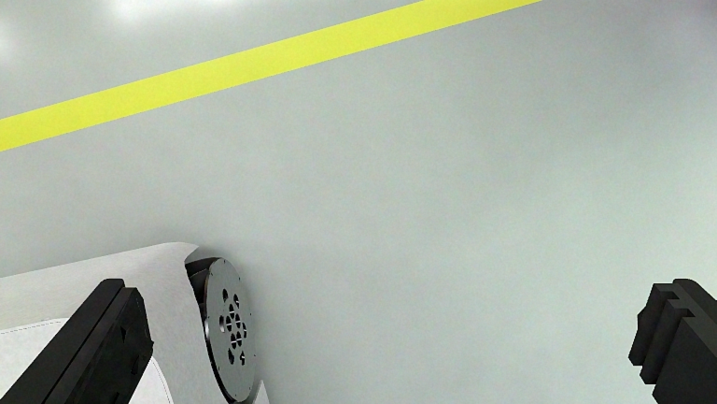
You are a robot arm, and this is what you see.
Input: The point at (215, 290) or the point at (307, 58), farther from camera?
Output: Between the point at (215, 290) and the point at (307, 58), the object deeper in the scene is the point at (307, 58).
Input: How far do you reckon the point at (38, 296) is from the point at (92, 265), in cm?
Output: Going straight from the point at (38, 296) to the point at (92, 265) covers 11.5 cm.
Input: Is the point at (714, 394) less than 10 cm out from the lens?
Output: Yes
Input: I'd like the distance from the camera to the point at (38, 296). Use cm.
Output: In camera coordinates, the point at (38, 296) has a depth of 53.3 cm.
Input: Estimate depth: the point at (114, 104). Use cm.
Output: The distance between the camera and the point at (114, 104) comes out to 72.2 cm.
